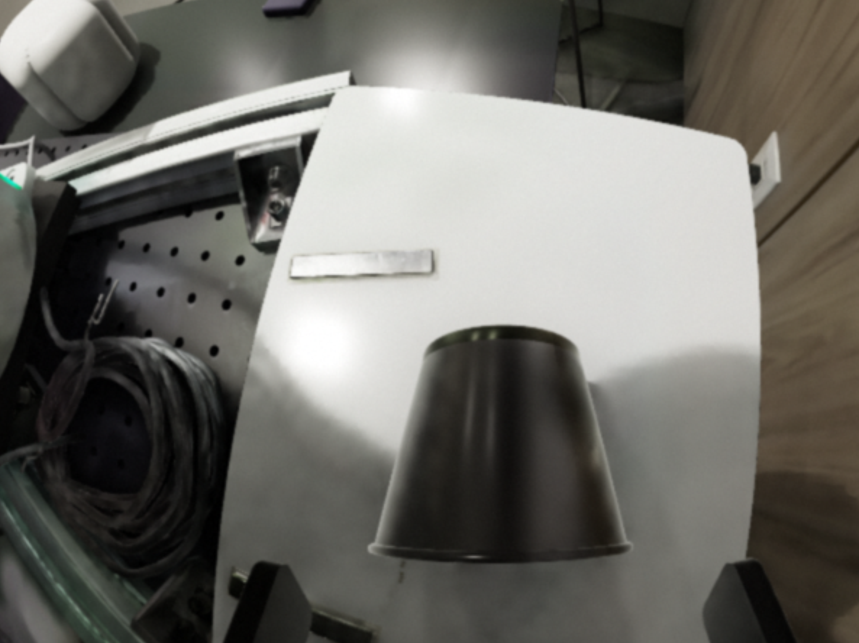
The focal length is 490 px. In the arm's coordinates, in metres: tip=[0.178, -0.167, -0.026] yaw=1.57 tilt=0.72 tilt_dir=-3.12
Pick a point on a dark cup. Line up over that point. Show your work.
Dark cup: at (454, 490)
Going straight down, the gripper lands at: (507, 516)
Gap right in the picture ≈ -0.012 m
Gap up in the picture ≈ 0.013 m
Picture right, in the arm's axes = (cos(yaw), sin(yaw)) = (cos(1.57), sin(1.57)) = (0.001, 1.000)
Picture up, in the arm's axes = (-sin(yaw), cos(yaw)) = (-1.000, 0.001)
Move = gap right × picture right + gap up × picture up = -0.012 × (0.001, 1.000) + 0.013 × (-1.000, 0.001) = (-0.013, -0.012) m
New position = tip + move = (0.178, -0.167) + (-0.013, -0.012) = (0.165, -0.179) m
Length of the move = √((-0.013)² + (-0.012)²) = 0.018 m
Lined up to begin with (within 0.02 m)? 0.018 < 0.02, so yes
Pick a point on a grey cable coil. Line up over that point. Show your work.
Grey cable coil: at (170, 413)
Going straight down, the gripper lands at: (507, 516)
Gap right in the picture ≈ -0.162 m
Gap up in the picture ≈ 0.030 m
Picture right, in the arm's axes = (cos(yaw), sin(yaw)) = (cos(1.57), sin(1.57)) = (0.001, 1.000)
Picture up, in the arm's axes = (-sin(yaw), cos(yaw)) = (-1.000, 0.001)
Move = gap right × picture right + gap up × picture up = -0.162 × (0.001, 1.000) + 0.030 × (-1.000, 0.001) = (-0.030, -0.162) m
New position = tip + move = (0.178, -0.167) + (-0.030, -0.162) = (0.148, -0.329) m
Length of the move = √((-0.030)² + (-0.162)²) = 0.165 m
Lined up to begin with (within 0.02 m)? 0.165 ≥ 0.02, so no
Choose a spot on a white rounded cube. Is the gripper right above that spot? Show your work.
White rounded cube: at (87, 73)
Going straight down, the gripper lands at: (507, 516)
Gap right in the picture ≈ -0.317 m
Gap up in the picture ≈ 0.265 m
Picture right, in the arm's axes = (cos(yaw), sin(yaw)) = (cos(1.57), sin(1.57)) = (0.001, 1.000)
Picture up, in the arm's axes = (-sin(yaw), cos(yaw)) = (-1.000, 0.001)
Move = gap right × picture right + gap up × picture up = -0.317 × (0.001, 1.000) + 0.265 × (-1.000, 0.001) = (-0.265, -0.317) m
New position = tip + move = (0.178, -0.167) + (-0.265, -0.317) = (-0.087, -0.484) m
Length of the move = √((-0.265)² + (-0.317)²) = 0.413 m
Lined up (within 0.02 m)? 0.413 ≥ 0.02, so no
